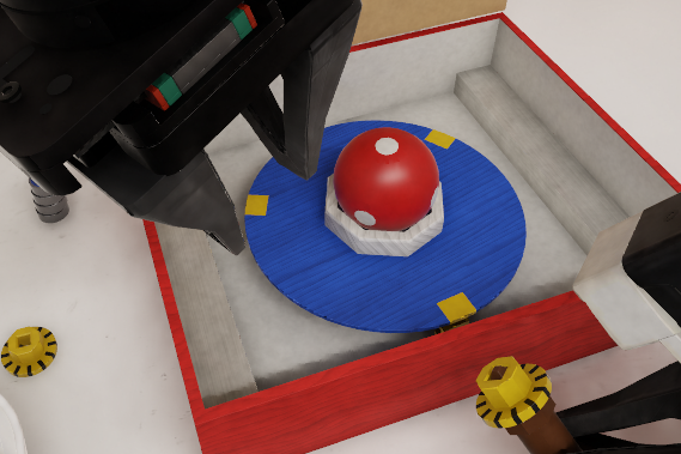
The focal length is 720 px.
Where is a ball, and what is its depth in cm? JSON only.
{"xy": [374, 195], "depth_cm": 40.8}
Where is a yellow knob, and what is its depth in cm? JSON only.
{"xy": [528, 398], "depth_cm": 27.8}
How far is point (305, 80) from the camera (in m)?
0.193
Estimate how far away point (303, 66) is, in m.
0.188
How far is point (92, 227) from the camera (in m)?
0.497
